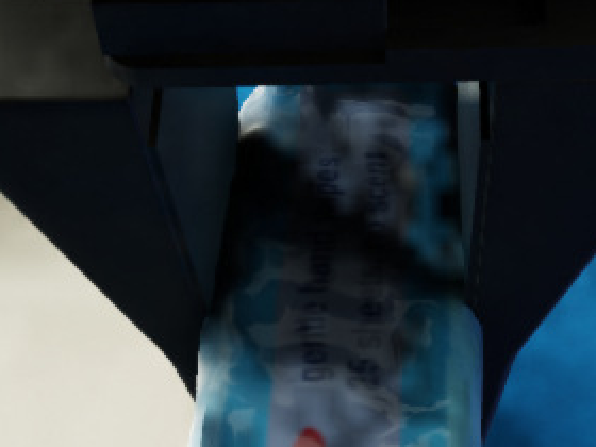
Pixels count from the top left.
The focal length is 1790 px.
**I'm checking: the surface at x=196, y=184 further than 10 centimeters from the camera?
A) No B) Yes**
B

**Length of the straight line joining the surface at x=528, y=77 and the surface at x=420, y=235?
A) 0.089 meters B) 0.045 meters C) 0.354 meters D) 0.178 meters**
B

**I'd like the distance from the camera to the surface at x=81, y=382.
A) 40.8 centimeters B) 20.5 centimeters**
A

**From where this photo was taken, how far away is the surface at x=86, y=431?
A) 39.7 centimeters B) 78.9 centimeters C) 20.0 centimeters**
A

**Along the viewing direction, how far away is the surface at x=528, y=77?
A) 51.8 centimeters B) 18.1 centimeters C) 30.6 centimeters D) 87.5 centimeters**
B

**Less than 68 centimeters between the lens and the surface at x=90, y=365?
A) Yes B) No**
A

